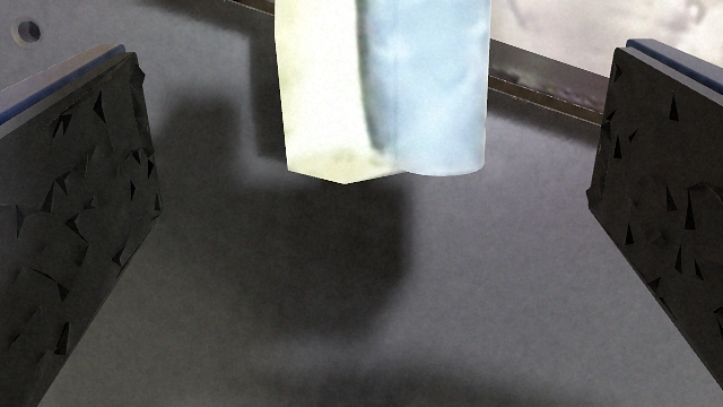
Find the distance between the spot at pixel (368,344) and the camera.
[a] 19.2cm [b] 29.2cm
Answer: [b]
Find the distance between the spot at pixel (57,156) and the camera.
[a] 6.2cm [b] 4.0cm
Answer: [a]
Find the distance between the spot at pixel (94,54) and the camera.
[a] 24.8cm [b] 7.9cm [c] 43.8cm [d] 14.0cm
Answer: [b]
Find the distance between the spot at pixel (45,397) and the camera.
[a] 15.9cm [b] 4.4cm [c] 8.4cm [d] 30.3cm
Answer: [d]
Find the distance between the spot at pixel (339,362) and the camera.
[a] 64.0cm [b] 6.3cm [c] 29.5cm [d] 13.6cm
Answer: [c]
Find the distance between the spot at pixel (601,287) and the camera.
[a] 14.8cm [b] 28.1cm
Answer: [b]
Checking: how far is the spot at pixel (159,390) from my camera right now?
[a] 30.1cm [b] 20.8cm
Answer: [a]
